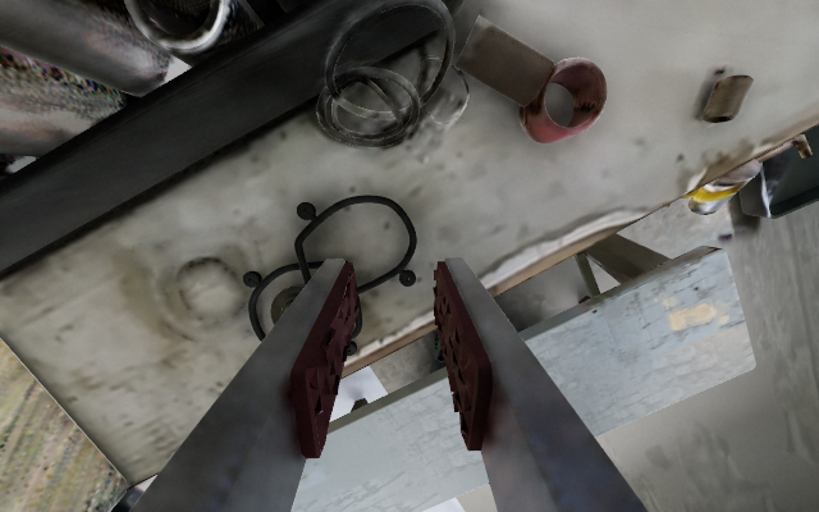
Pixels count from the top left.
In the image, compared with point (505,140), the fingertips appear lower.
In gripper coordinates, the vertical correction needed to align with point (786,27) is 7.3 cm up.
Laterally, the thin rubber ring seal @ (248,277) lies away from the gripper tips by 5.1 cm to the left.
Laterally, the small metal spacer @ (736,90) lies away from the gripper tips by 10.2 cm to the right.
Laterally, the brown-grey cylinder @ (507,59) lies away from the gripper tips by 3.1 cm to the right.
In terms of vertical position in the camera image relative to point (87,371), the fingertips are further up.
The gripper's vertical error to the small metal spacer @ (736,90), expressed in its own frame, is 5.3 cm up.
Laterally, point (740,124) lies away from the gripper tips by 11.6 cm to the right.
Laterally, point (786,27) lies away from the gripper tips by 12.3 cm to the right.
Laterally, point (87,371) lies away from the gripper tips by 11.8 cm to the left.
